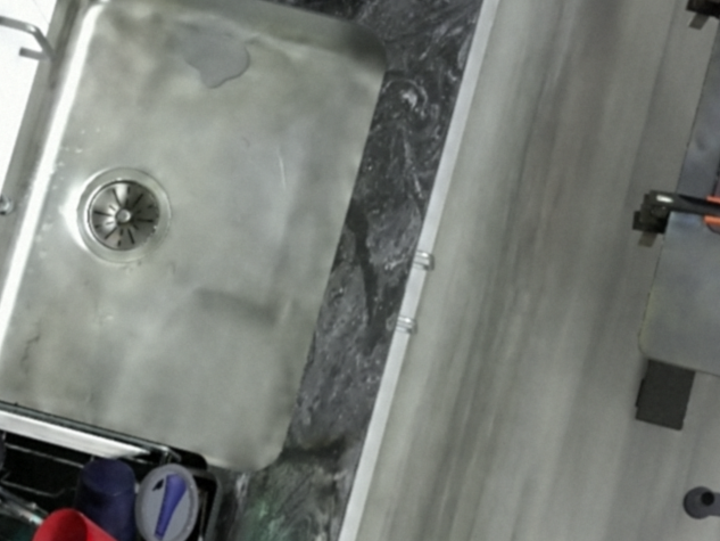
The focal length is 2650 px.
Is pixel column 524, row 17 less than 9 meters from the camera?
yes
Which of these is closer to the viewer: pixel column 264, row 442 or pixel column 379, row 489?
Going with pixel column 264, row 442.
Compare the depth of the white rectangular plate at pixel column 13, row 421 and pixel column 538, row 90. Which is farther?
Pixel column 538, row 90, by depth.
Guess how far pixel column 213, row 440 is from the lens.
Estimated at 3.12 meters.
Guess how far pixel column 228, row 199 is from the lens.
3.17 meters from the camera.
the depth at pixel column 205, row 108?
I'd estimate 3.18 meters.
Could you tell me how far apart pixel column 213, row 440 and the white rectangular plate at pixel column 13, row 421 really are?
About 0.42 meters, straight-line.
